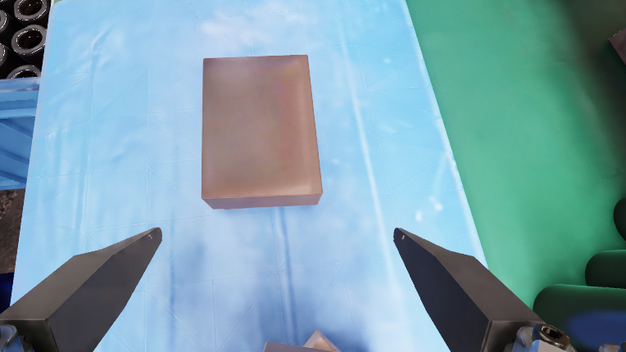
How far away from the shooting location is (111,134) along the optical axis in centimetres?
22.9

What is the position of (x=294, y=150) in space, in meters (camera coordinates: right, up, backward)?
(-0.013, 0.016, -0.179)

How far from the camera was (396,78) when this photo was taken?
0.270 m

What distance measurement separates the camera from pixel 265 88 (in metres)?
0.192

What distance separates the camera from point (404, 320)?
20.3cm

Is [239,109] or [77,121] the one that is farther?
[77,121]

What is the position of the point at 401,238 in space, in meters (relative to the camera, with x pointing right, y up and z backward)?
(0.035, -0.026, -0.116)

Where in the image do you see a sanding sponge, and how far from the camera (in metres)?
(240, 148), 0.177 metres

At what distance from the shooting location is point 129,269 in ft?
0.293

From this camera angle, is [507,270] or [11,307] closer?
[11,307]

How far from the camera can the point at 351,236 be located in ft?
0.719

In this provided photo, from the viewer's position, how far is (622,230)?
0.239m

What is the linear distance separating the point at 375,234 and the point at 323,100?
0.127m

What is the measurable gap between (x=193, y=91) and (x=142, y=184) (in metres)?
0.096

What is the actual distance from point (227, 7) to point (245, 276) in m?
0.263

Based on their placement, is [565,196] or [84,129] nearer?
[84,129]

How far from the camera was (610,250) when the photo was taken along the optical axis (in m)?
0.230

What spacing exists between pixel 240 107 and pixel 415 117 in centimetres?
15.8
